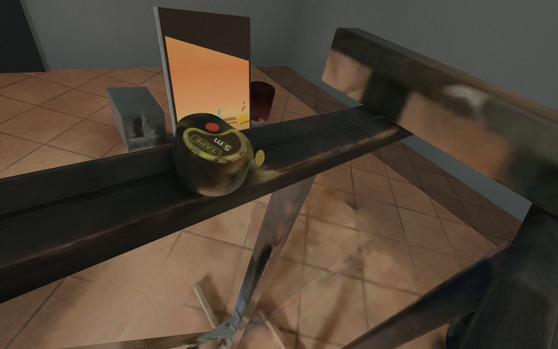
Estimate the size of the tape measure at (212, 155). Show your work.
Physical span ~ 6.1 cm
Edges: (173, 141), (248, 169)
Apparent span = sqrt((248 - 173)**2 + (169 - 141)**2) = 80 px
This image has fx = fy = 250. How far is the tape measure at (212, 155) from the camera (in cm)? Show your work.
Distance from the camera = focal length * physical span / apparent span = 250 * 6.1 / 80 = 19.1 cm
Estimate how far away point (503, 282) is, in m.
0.21
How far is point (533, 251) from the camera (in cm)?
22.7
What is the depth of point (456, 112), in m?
0.30
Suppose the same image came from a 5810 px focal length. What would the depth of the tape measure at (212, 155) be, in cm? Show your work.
Distance from the camera = focal length * physical span / apparent span = 5810 * 6.1 / 80 = 443.0 cm
